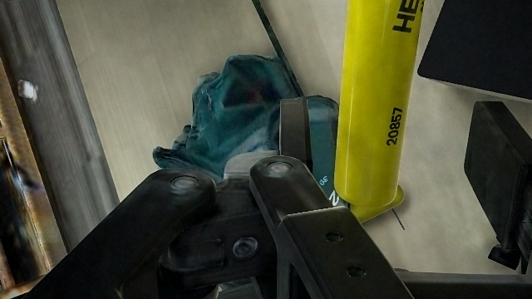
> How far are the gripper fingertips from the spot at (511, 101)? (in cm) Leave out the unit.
18.6
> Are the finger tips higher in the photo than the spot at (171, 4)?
no
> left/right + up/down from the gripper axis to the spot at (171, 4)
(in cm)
11.6 left, then 5.2 down
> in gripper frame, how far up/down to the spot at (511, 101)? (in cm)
5.5 down
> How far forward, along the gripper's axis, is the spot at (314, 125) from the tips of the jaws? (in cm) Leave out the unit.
19.8
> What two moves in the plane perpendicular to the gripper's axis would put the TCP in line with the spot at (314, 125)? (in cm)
0.7 left, then 9.1 down
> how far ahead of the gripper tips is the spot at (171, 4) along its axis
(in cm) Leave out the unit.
34.0
